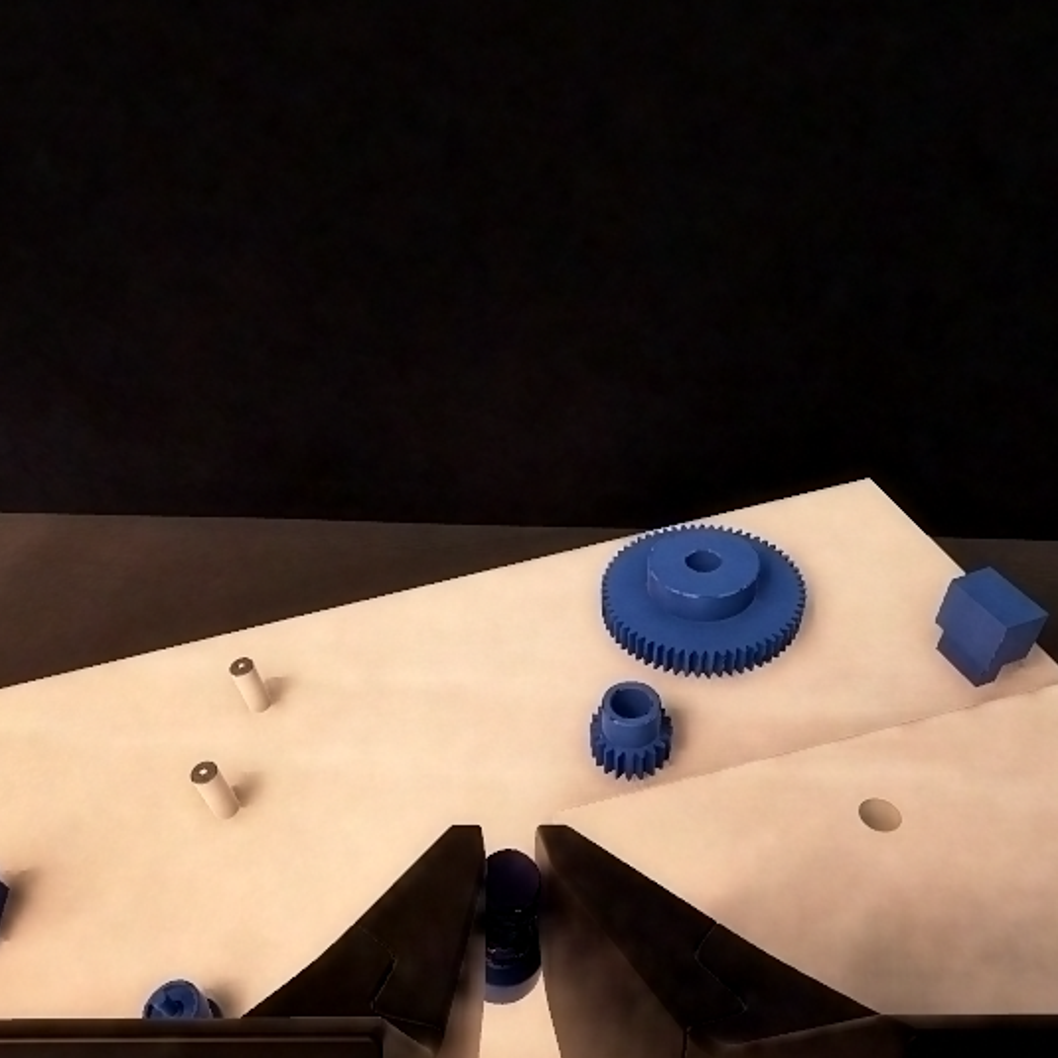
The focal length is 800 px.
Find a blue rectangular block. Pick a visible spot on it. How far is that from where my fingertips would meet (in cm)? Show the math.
Where the fingertips would meet: pixel (501, 868), depth ≈ 10.8 cm
Blue rectangular block: pixel (987, 601), depth ≈ 21.4 cm
Forward = object depth − fingertip depth = 21.4 − 10.8 = 10.6 cm
Right of the fingertips ≈ 13.5 cm
Down from the fingertips ≈ -4.2 cm
Total distance = √(forward² + right² + down²) = √(10.6² + 13.5² + (-4.2)²) = 17.7 cm
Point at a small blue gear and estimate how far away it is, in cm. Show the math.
Pixel: (618, 737)
Opposite edges: (631, 681), (631, 779)
Size in the image = 779 − 681 = 98 px
Real size ≈ 2.7 cm
Depth = focal length × real size / size in the image = 800 × 2.7 / 98 = 22.0 cm
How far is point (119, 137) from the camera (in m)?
0.620
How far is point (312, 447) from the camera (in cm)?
86.3
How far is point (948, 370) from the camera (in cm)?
65.6
